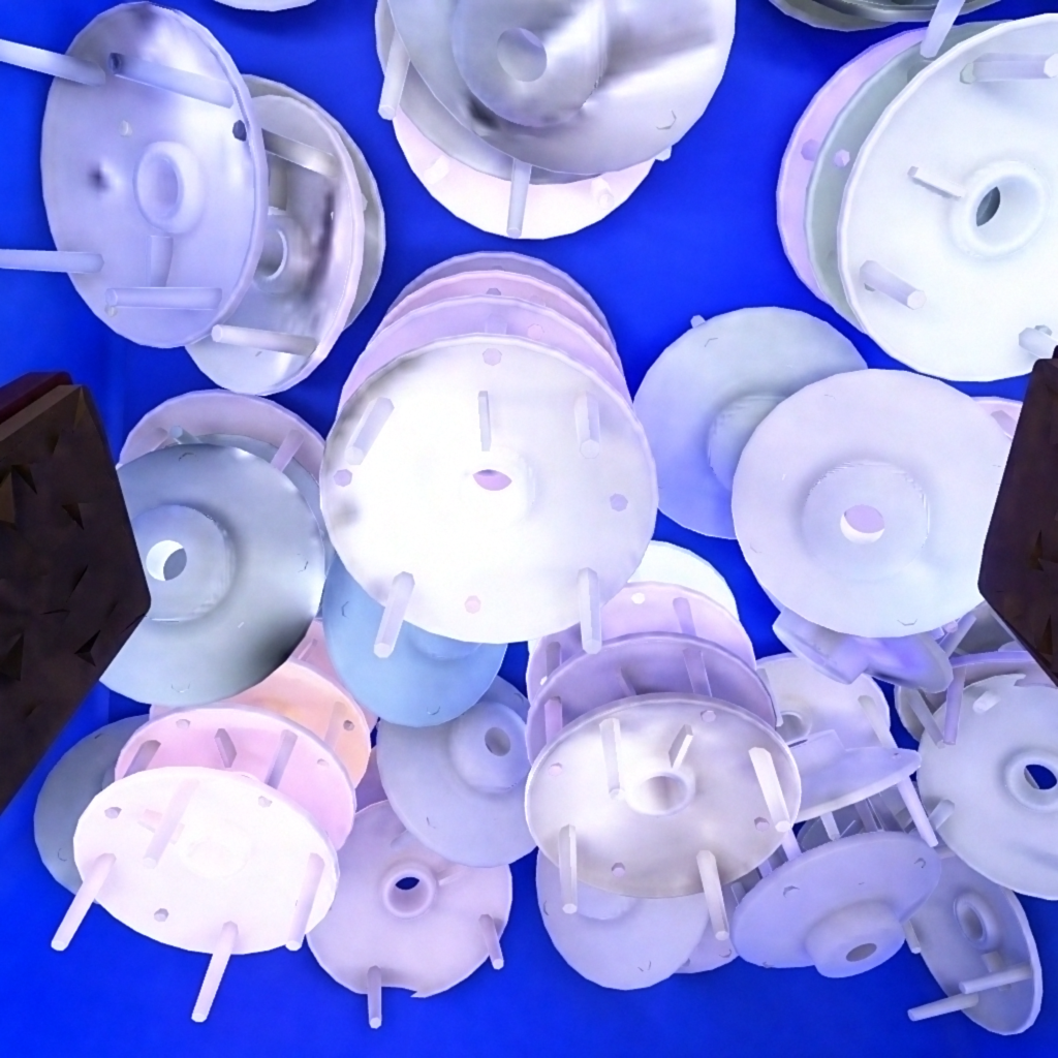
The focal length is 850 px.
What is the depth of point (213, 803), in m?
0.275
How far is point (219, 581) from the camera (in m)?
0.252
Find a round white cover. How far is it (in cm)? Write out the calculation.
Pixel: (409, 518)
Edge pixels: (320, 497), (658, 490)
Apparent span = √((658 - 320)² + (497 - 490)²) = 338 px
Real span ≈ 8.5 cm
Depth = focal length · real span / apparent span = 850 · 8.5 / 338 = 21.4 cm
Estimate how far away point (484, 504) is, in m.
0.227
